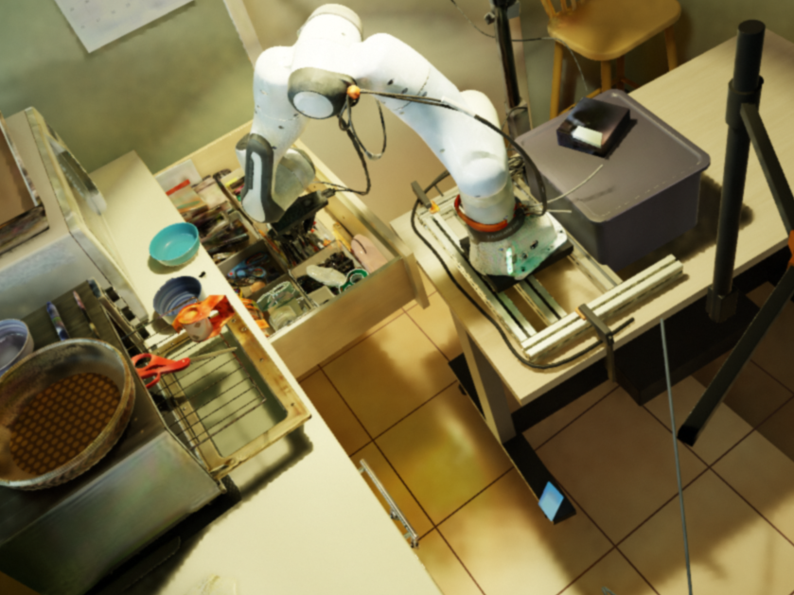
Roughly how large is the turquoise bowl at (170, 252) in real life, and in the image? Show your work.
Physical span ≈ 11.7 cm
Edges: (159, 261), (193, 226)
Span in the image = √((193 − 159)² + (261 − 226)²) = 49 px
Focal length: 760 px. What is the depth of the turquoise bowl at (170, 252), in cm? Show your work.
Distance = focal length × physical span / span in the image = 760 × 11.7 / 49 = 181.5 cm
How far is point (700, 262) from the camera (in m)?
1.667
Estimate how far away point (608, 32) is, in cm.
251.6
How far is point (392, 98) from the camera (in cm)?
131.9
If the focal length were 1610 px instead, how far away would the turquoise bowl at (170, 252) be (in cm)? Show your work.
Distance = focal length × physical span / span in the image = 1610 × 11.7 / 49 = 384.4 cm
